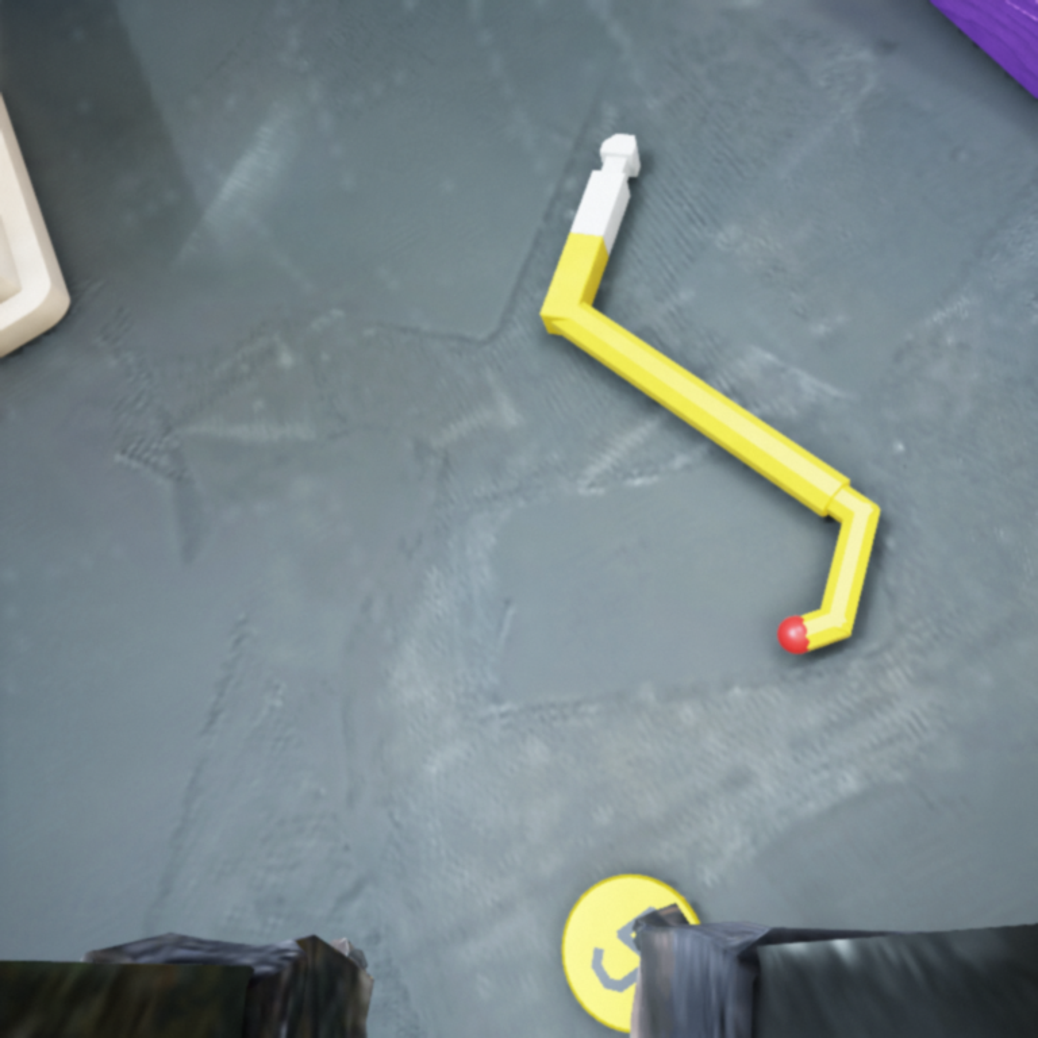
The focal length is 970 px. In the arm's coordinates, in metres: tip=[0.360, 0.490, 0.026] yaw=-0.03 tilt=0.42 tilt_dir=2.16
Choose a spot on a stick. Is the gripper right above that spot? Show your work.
Stick: pixel (852, 507)
Spot straight below the gripper: (638, 946)
Offset right in the image ~ 0.044 m
Offset up in the image ~ 0.076 m
Image right, in the arm's axes = (cos(yaw), sin(yaw)) = (cos(-0.03), sin(-0.03)) = (1.000, -0.030)
Image up, in the arm's axes = (-sin(yaw), cos(yaw)) = (0.030, 1.000)
Move = offset right * image right + offset up * image up = 0.044 * (1.000, -0.030) + 0.076 * (0.030, 1.000) = (0.046, 0.075) m
New position = tip + move = (0.360, 0.490) + (0.046, 0.075) = (0.406, 0.565) m
Length of the move = sqrt(0.046**2 + 0.075**2) = 0.088 m
Lined up (within 0.02 m)? 0.088 >= 0.02, so no
